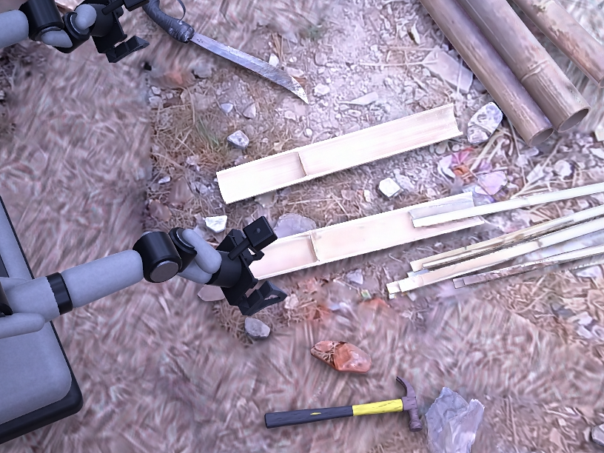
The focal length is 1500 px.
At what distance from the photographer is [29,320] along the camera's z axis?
7.309 feet

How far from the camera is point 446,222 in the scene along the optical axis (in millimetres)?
3006

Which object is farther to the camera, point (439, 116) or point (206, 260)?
point (439, 116)

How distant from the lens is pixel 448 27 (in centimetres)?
313.7

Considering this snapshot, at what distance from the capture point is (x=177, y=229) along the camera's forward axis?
7.766ft

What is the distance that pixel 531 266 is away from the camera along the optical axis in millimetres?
2961

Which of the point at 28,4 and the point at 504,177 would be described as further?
the point at 504,177

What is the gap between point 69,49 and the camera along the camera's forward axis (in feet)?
8.384

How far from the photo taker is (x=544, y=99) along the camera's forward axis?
3026 mm

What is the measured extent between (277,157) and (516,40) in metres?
0.542

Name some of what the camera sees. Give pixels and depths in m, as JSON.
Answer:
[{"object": "pale bamboo half pole", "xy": [386, 229], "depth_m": 2.994}, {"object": "hammer", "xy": [344, 411], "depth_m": 2.808}, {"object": "machete", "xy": [180, 32], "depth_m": 3.144}, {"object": "pale bamboo strip", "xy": [523, 203], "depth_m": 3.025}]

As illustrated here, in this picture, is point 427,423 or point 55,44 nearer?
point 55,44

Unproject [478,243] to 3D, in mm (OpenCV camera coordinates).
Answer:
(352, 33, 2988)

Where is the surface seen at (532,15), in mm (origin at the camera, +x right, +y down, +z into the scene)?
(487, -445, 3163)

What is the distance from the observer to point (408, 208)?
298.8 centimetres

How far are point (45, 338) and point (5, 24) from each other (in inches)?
22.63

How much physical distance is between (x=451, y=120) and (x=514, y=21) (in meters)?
0.238

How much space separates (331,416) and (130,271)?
26.57 inches
